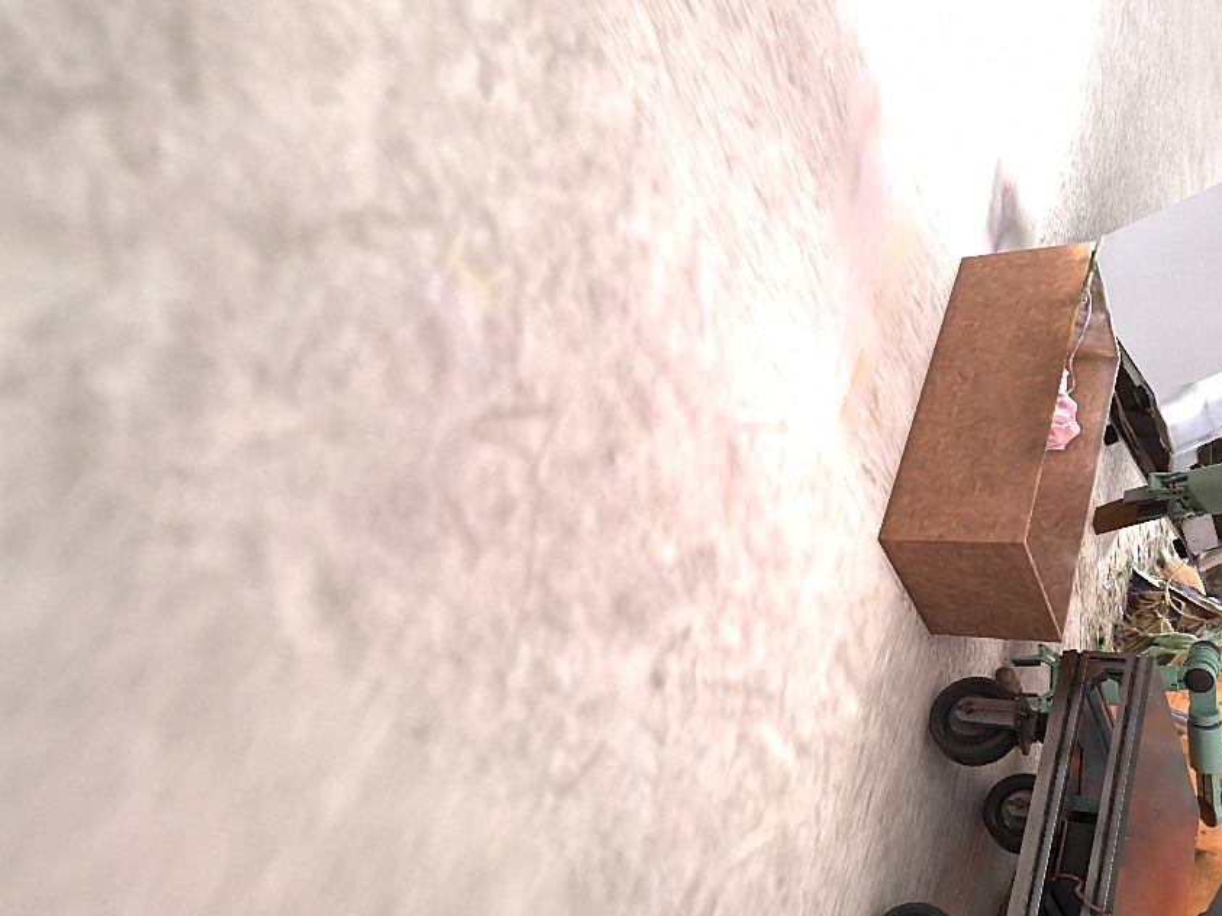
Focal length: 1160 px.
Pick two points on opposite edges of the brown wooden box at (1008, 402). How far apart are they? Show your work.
Real span ≈ 66.6 cm
Edge pixels: (960, 636), (1040, 248)
Span in pixels = √((1040 - 960)² + (636 - 248)²) = 396 px
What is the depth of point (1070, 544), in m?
1.914
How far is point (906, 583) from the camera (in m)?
1.826
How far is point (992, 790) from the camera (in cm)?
216.4
